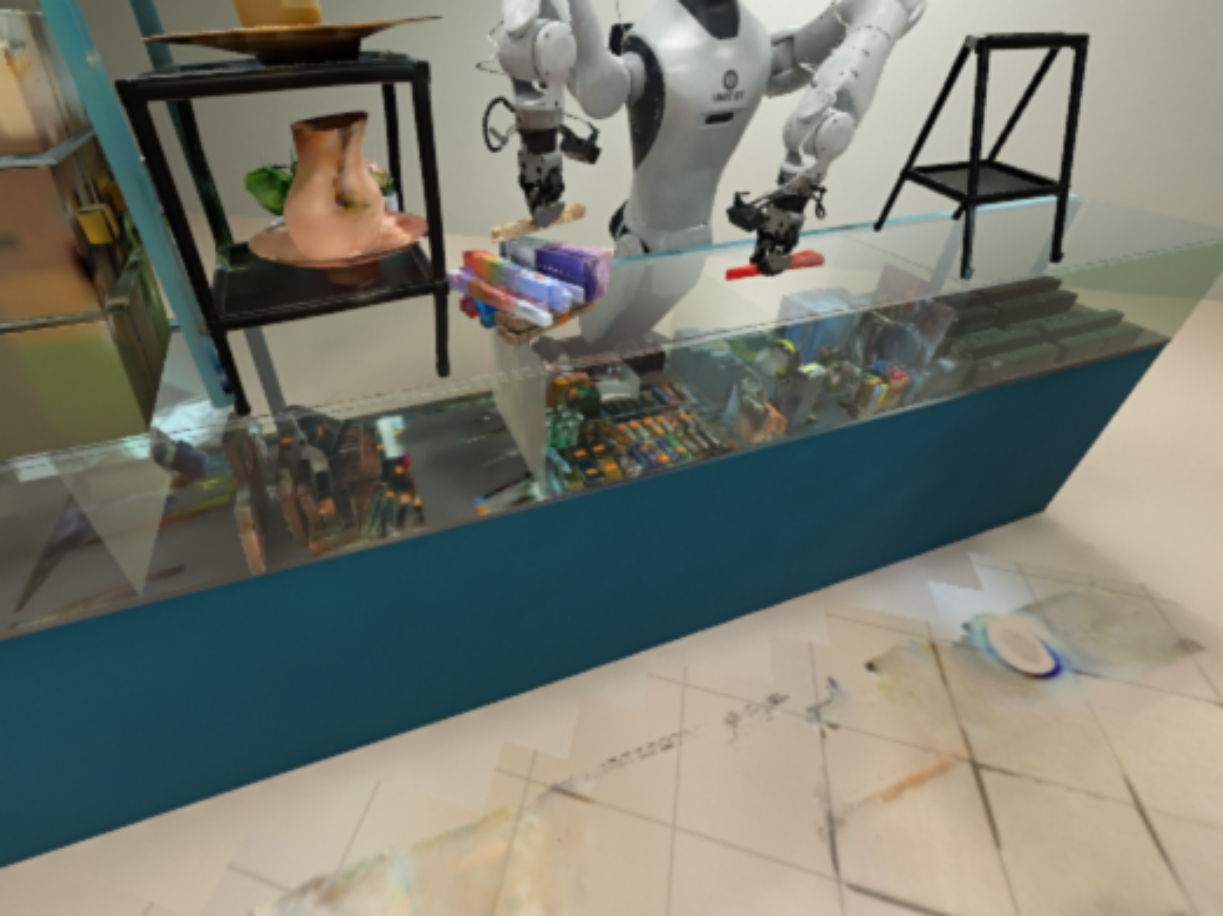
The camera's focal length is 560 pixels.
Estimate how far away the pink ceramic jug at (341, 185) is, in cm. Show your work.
Physical span ≈ 11.0 cm
Opposite edges: (288, 192), (374, 181)
Apparent span = √((374 − 288)² + (192 − 181)²) = 87 px
Depth = focal length × physical span ÷ apparent span = 560 × 11.0 ÷ 87 = 70.8 cm
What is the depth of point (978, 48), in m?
1.003
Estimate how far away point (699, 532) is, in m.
1.238
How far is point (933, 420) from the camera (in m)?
1.305
